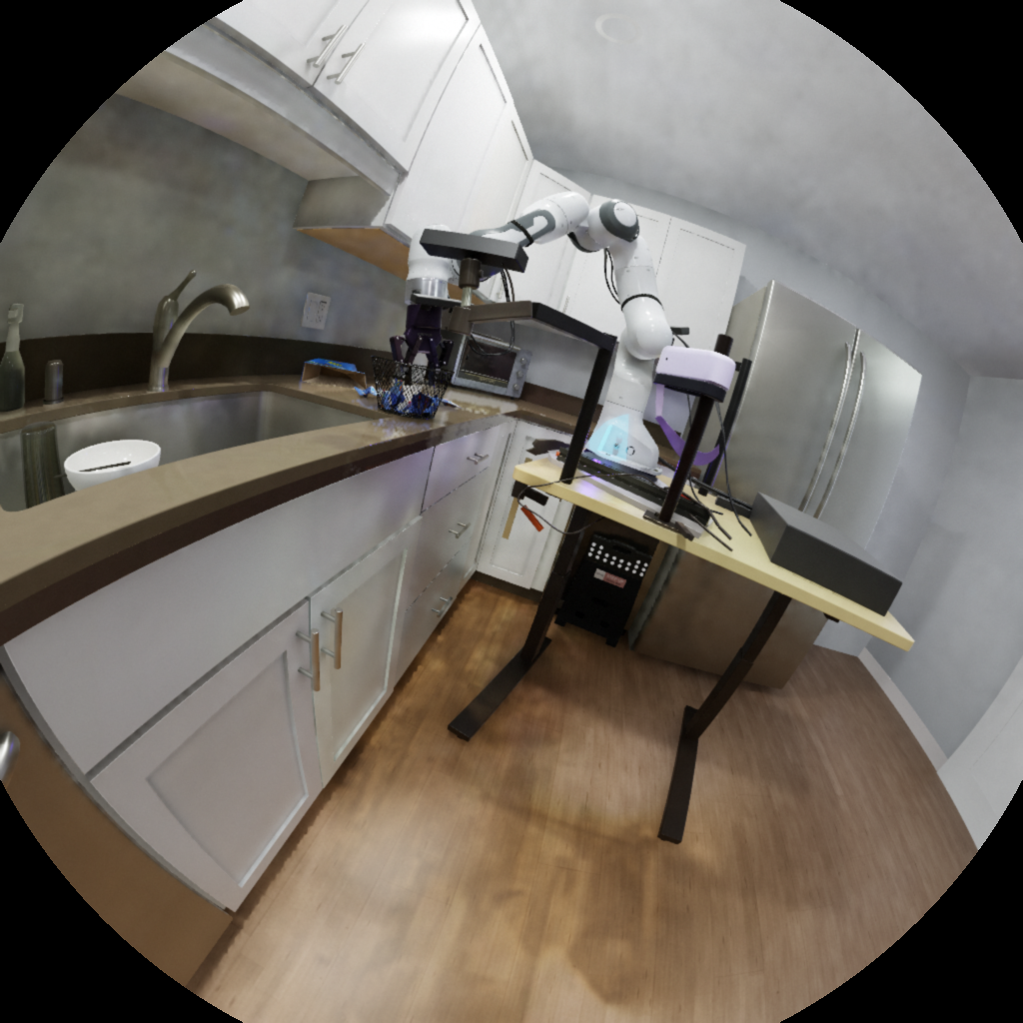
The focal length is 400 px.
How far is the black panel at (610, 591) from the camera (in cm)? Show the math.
Actual size: about 29.3 cm
Edge pixels: (575, 577), (634, 602)
Apparent size = sqrt((634 - 575)^2 + (602 - 577)^2) = 64 px
Depth = focal length * actual size / apparent size = 400 * 29.3 / 64 = 183.1 cm
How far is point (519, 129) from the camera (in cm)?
106.5
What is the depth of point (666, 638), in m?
1.65
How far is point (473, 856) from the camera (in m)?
0.73
